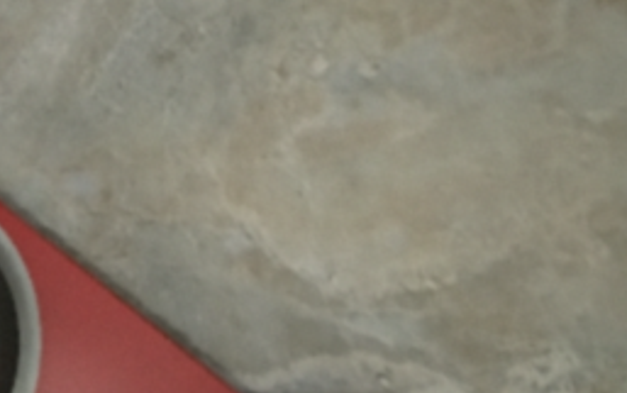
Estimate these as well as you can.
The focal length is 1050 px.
1. Judging by depth only, is the spot at (150, 79) nearer to the viewer than the spot at (494, 374)? (Y/N)
N
2. Verify: the spot at (447, 59) has smaller depth from the camera than the spot at (71, 8). (Y/N)
Y
3. In this photo, does the spot at (79, 367) lie less than 0.16 meters from the point the shot was taken from? (Y/N)
N
4. Work out how far the spot at (489, 162) is from the camera's viewpoint. I need it in meters. Roughly is fine. Number only.
0.31
5. What distance separates the spot at (494, 374) from the spot at (71, 8), in meters? Roughly is fine. Number only.
0.19
6. What is the distance between the camera and the spot at (257, 101), in meters? Roughly is fine. Number only.
0.33
